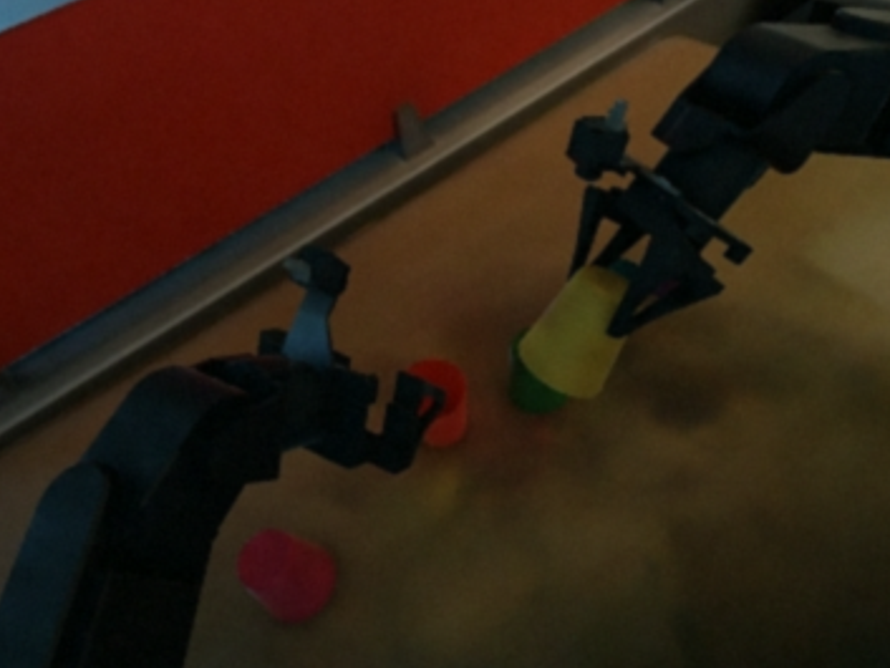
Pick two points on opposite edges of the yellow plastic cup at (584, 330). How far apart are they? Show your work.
Physical size ≈ 6.3 cm
Endpoints: (552, 305), (617, 357)
Size in the image = √((617 − 552)² + (357 − 305)²) = 83 px
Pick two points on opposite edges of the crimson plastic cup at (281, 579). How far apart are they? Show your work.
Physical size ≈ 6.9 cm
Endpoints: (267, 609), (302, 539)
Size in the image = √((302 − 267)² + (609 − 539)²) = 78 px
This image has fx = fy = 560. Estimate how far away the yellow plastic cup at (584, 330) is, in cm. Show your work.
Distance = focal length × physical size / size in the image = 560 × 6.3 / 83 = 42.5 cm
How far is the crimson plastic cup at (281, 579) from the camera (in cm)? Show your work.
Distance = focal length × physical size / size in the image = 560 × 6.9 / 78 = 49.5 cm
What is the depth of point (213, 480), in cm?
29.8
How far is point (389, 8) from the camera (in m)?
0.74
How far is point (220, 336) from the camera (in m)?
0.78
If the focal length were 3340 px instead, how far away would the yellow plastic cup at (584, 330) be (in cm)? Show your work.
Distance = focal length × physical size / size in the image = 3340 × 6.3 / 83 = 253.5 cm
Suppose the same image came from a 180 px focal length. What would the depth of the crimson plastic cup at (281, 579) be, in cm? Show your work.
Distance = focal length × physical size / size in the image = 180 × 6.9 / 78 = 15.9 cm
